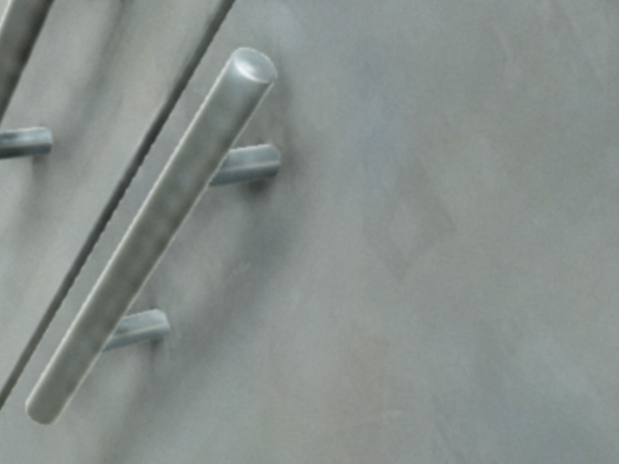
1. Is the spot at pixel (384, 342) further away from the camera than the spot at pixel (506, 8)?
yes
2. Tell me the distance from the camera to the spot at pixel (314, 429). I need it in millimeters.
~323mm
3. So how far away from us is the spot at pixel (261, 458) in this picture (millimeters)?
~341mm
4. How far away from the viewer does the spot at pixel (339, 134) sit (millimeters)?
~300mm
